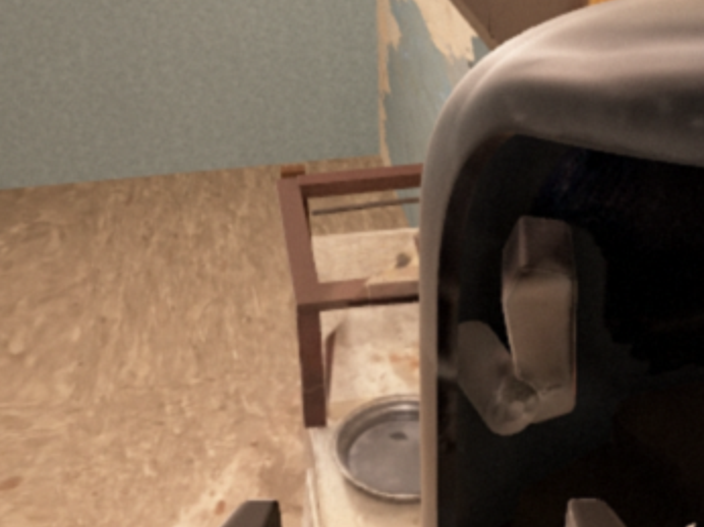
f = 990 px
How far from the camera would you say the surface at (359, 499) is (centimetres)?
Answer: 110.6
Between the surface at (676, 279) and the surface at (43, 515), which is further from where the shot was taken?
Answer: surface at (43, 515)
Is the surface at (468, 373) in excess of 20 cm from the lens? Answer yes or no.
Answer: no
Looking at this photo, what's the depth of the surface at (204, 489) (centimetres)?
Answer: 182.9
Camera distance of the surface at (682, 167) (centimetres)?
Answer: 12.5
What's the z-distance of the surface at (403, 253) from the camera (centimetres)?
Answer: 154.6
